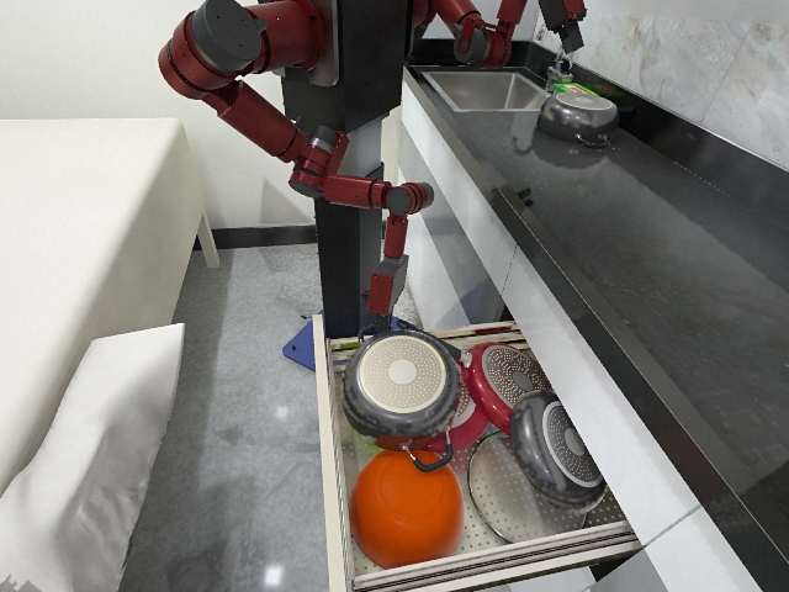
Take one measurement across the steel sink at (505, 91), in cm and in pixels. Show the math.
Physical size ≈ 43.3 cm
Edges: (437, 91), (547, 91)
Apparent size = 547 - 437 = 110 px
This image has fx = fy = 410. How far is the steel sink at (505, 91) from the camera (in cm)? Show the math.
Depth = focal length * physical size / apparent size = 410 * 43.3 / 110 = 161.4 cm
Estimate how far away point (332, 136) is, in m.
0.936
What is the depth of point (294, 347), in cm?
164.8
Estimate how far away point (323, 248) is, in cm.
134.5
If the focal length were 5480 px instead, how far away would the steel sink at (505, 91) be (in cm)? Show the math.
Depth = focal length * physical size / apparent size = 5480 * 43.3 / 110 = 2157.1 cm
